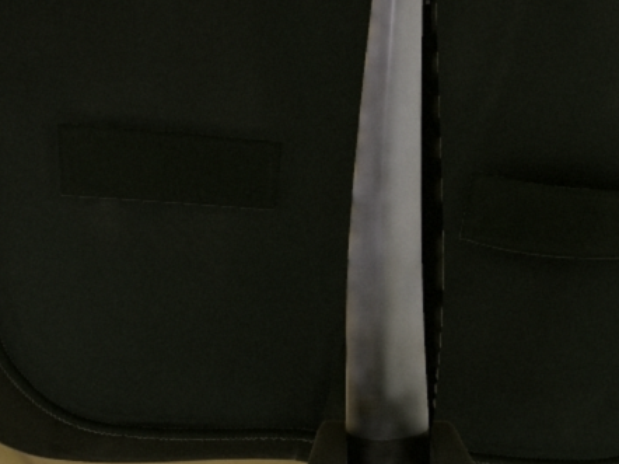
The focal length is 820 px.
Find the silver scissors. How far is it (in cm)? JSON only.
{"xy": [392, 394], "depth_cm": 9.9}
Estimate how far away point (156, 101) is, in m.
0.157
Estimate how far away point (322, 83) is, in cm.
15.7
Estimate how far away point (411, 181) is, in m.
0.084
